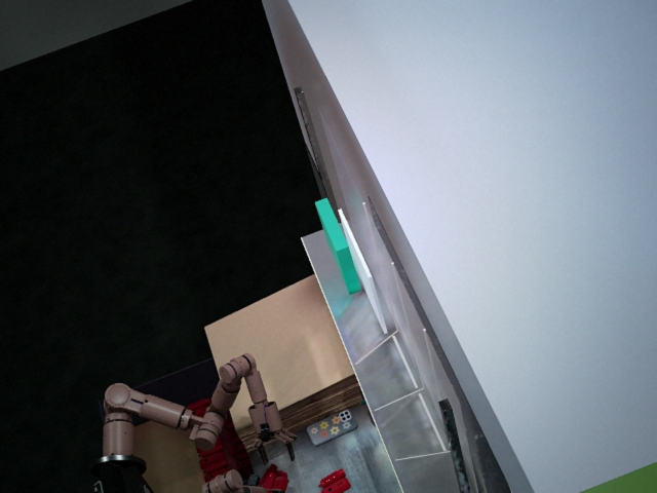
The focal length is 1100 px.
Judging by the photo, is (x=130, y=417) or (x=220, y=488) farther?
(x=130, y=417)

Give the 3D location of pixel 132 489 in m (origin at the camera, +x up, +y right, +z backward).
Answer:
(-0.697, -0.561, -3.144)

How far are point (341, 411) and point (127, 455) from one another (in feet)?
2.438

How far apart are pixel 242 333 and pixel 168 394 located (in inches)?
20.65

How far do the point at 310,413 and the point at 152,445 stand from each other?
79.4cm

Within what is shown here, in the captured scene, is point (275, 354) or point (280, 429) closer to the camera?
point (280, 429)

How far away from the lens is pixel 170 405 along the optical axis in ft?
10.994

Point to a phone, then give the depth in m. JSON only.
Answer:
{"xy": [320, 428], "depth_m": 3.597}

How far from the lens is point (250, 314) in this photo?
3.764 m

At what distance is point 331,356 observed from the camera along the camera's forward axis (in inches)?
140.76

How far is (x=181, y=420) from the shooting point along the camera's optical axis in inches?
131.70

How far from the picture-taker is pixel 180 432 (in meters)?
4.073

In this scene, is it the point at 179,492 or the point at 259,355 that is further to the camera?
the point at 179,492

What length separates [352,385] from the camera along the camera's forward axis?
3553 millimetres

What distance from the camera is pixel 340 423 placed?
359.4cm

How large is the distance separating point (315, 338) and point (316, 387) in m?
0.192

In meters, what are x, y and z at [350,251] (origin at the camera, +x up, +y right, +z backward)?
(-0.014, 0.068, -3.387)

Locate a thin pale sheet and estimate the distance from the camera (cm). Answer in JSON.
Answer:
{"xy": [365, 274], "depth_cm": 312.6}

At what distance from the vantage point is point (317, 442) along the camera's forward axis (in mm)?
3567
